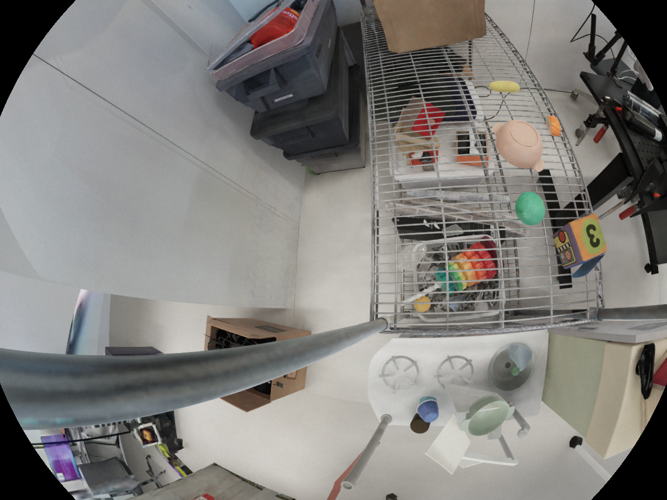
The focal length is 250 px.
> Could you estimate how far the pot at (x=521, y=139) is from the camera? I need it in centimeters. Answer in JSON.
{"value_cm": 38.1}
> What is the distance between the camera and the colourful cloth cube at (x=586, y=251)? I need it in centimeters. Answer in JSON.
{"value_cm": 27.5}
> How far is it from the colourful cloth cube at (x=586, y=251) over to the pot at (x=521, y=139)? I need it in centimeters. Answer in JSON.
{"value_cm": 26.3}
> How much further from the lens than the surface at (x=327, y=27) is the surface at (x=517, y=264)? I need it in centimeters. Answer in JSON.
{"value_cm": 14.6}
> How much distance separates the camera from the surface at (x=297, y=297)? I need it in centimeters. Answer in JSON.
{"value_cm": 136.0}
